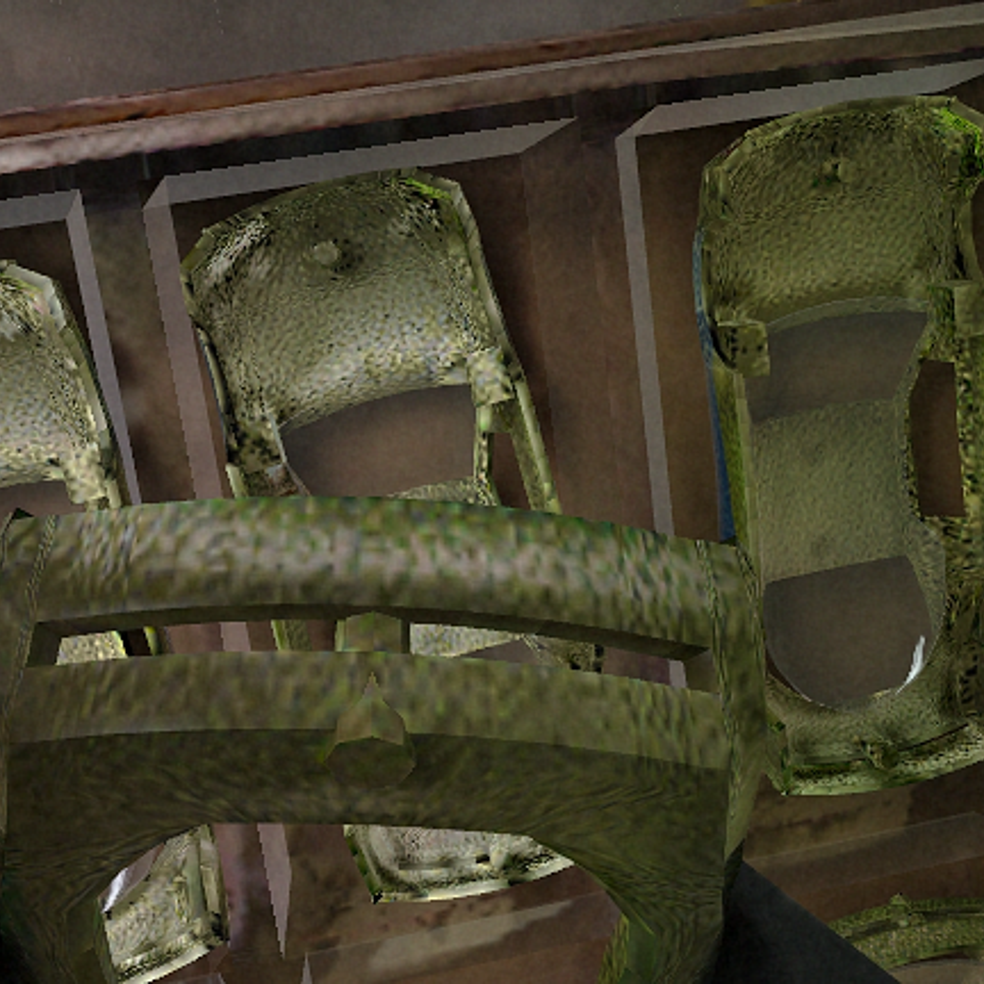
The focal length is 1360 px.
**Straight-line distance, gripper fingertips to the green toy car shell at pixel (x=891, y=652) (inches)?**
7.2 in.

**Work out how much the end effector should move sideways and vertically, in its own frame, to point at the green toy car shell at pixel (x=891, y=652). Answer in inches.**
4.0 in to the right, then 2.4 in down.

